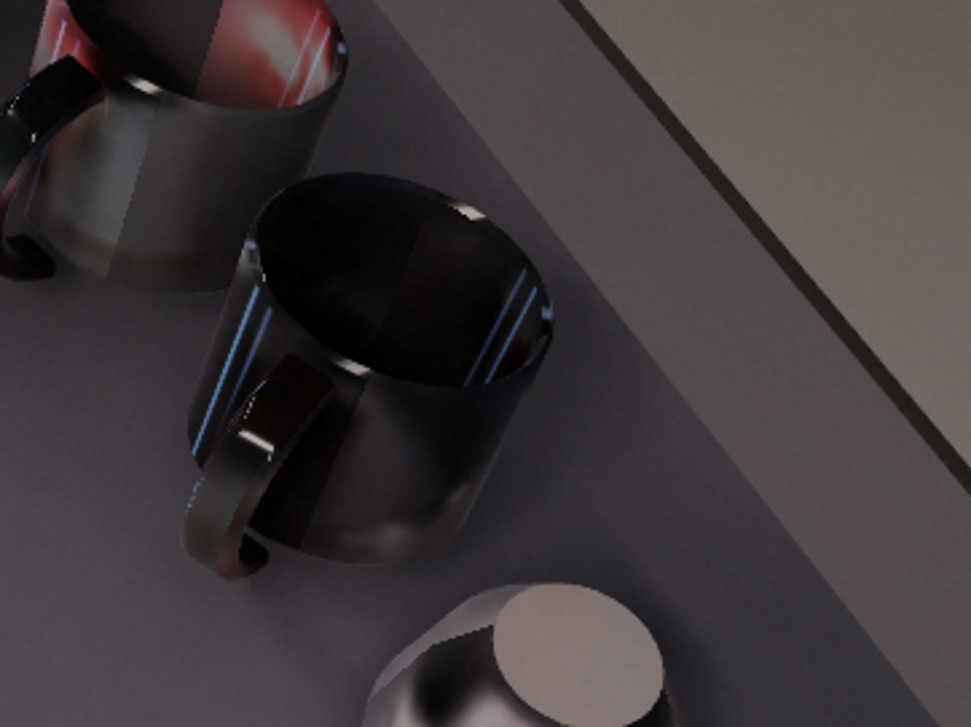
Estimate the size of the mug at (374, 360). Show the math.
Physical span: about 10.4 cm
Opposite edges: (308, 555), (433, 188)
Span in the image = sqrt((433 - 308)^2 + (555 - 188)^2) = 388 px
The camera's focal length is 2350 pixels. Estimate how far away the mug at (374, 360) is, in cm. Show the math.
Distance from the camera = focal length * physical span / span in the image = 2350 * 10.4 / 388 = 63.0 cm
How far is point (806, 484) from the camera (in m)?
0.293
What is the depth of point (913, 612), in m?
0.284
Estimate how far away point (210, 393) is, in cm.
61.1
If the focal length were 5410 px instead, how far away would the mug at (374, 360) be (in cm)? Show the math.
Distance from the camera = focal length * physical span / span in the image = 5410 * 10.4 / 388 = 145.0 cm
